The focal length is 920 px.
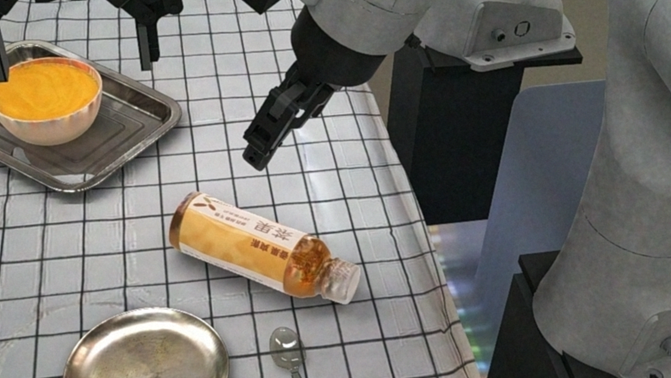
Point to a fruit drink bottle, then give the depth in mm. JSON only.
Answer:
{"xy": [309, 261], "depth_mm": 839}

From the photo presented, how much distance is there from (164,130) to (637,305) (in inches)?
21.23

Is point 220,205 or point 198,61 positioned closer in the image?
point 220,205

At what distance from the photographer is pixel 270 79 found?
3.721ft

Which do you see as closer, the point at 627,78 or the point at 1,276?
the point at 627,78

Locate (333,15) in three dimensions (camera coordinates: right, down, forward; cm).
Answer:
(-0.2, -12.5, 66.2)

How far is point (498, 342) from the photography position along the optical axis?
3.211 feet

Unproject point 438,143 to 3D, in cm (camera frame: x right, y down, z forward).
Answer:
(14.2, -6.3, 126.6)

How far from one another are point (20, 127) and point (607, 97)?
0.598m

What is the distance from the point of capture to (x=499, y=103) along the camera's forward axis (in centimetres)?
123.6

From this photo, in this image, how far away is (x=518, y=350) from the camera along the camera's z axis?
919mm

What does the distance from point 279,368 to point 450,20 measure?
1.769ft

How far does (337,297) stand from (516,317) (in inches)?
7.71

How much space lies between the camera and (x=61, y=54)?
43.99 inches

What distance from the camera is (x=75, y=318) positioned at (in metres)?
0.849

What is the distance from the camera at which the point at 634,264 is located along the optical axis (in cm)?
74.5

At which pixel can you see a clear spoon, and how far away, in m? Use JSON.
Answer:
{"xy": [282, 349], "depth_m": 0.831}

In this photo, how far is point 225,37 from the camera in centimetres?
119.7

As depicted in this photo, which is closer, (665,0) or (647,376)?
(665,0)
